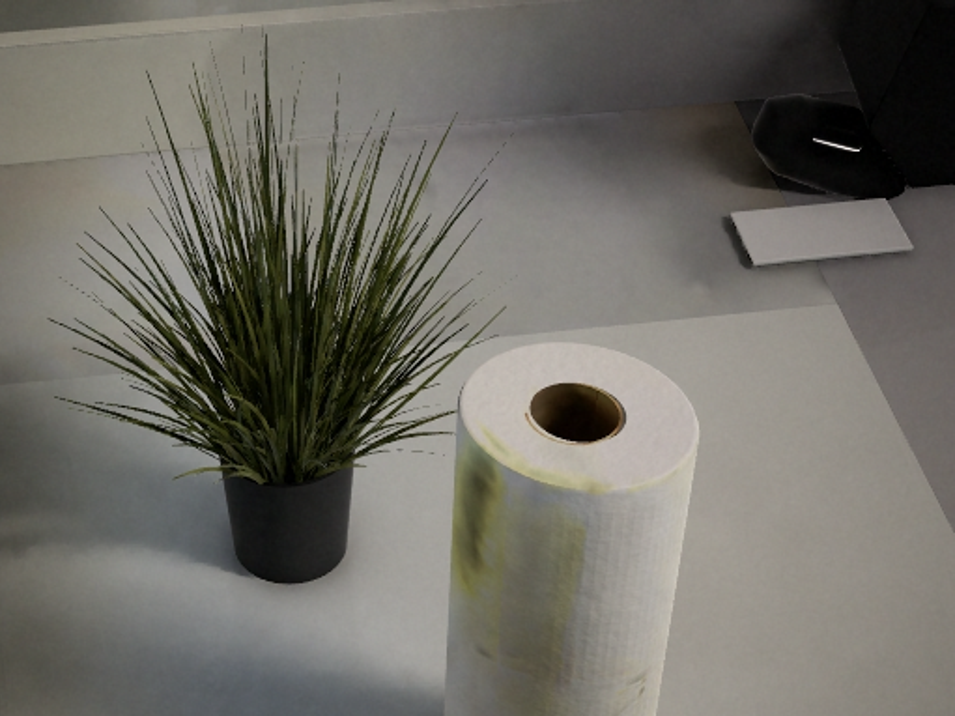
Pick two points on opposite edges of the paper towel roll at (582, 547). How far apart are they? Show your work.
Actual span ≈ 10.5 cm
Edge pixels: (452, 542), (680, 552)
Span in pixels = √((680 − 452)² + (552 − 542)²) = 228 px
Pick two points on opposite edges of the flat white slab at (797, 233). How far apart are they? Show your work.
Actual span ≈ 11.6 cm
Edge pixels: (740, 239), (899, 224)
Span in pixels = √((899 − 740)² + (239 − 224)²) = 160 px
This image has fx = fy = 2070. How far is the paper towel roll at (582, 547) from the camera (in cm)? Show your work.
Depth = focal length × actual span / span in pixels = 2070 × 10.5 / 228 = 95.3 cm
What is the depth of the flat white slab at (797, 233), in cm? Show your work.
Depth = focal length × actual span / span in pixels = 2070 × 11.6 / 160 = 150.1 cm
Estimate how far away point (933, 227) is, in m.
1.478
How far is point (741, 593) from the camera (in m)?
1.211
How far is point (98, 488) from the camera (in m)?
1.281
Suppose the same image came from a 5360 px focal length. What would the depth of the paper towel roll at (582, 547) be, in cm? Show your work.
Depth = focal length × actual span / span in pixels = 5360 × 10.5 / 228 = 246.8 cm
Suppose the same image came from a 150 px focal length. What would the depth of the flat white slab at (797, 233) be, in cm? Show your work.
Depth = focal length × actual span / span in pixels = 150 × 11.6 / 160 = 10.9 cm
